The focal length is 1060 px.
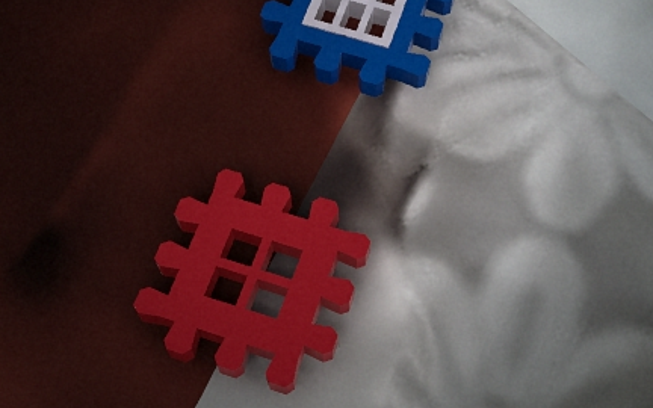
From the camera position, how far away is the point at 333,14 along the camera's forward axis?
0.969ft

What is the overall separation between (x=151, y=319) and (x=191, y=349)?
1.4cm

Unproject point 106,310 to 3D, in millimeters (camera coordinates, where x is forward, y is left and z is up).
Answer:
(259, 53, -26)

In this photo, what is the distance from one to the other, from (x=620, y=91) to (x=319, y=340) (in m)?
0.107

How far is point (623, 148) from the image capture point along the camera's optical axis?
0.275m

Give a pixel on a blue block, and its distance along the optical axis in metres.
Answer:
[411,3], 0.288 metres

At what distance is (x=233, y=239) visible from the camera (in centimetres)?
26.5

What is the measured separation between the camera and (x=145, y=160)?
27.6cm

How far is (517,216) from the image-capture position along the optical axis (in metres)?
0.267

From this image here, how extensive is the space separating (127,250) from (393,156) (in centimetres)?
7.1

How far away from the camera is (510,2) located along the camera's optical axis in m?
0.295

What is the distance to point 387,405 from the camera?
0.811ft

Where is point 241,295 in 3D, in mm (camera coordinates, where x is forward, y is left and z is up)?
(253, 20, -22)

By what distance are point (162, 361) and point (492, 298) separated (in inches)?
3.17

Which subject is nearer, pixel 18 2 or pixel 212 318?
pixel 212 318

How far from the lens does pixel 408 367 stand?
0.251 metres

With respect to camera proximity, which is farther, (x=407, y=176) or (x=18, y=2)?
(x=18, y=2)

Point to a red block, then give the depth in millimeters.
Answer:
(272, 343), 247 millimeters
